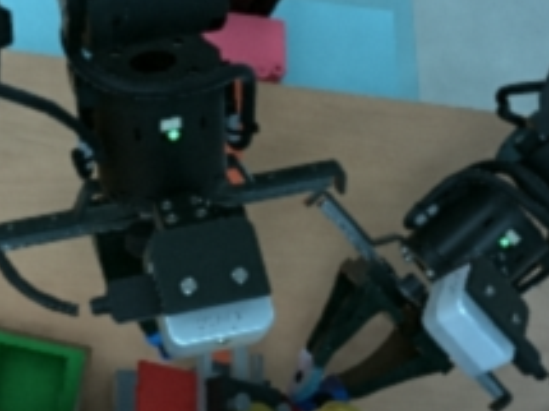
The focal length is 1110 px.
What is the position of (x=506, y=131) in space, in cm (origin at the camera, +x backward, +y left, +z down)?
(-82.1, -16.2, -5.2)

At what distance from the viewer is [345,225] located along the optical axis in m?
0.629

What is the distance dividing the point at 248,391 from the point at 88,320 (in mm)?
125

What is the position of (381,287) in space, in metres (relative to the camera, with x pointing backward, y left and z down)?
(-0.627, -0.058, 0.046)

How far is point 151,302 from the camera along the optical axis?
0.417 meters

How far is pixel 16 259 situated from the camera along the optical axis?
0.668 meters

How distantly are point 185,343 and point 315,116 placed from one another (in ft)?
1.258

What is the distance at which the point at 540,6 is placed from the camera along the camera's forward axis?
6.118ft

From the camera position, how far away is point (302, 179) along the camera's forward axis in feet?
1.667

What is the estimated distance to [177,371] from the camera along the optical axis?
589mm

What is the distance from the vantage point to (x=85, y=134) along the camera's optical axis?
0.443 metres

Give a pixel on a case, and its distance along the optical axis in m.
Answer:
(3, 402), 0.626 m

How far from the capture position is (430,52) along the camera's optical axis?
69.44 inches

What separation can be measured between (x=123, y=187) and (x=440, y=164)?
37.5 centimetres
